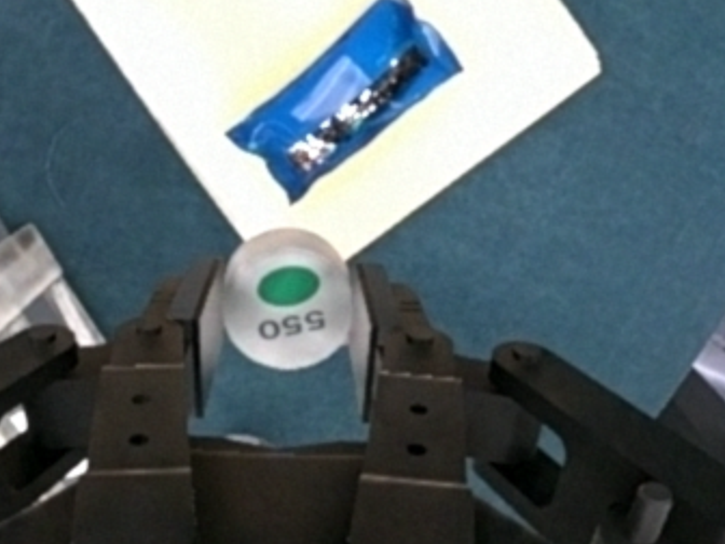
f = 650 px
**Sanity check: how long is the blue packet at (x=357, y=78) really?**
12.0 centimetres

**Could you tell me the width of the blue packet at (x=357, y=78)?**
5.2 centimetres

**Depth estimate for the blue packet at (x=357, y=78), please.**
32.8 centimetres

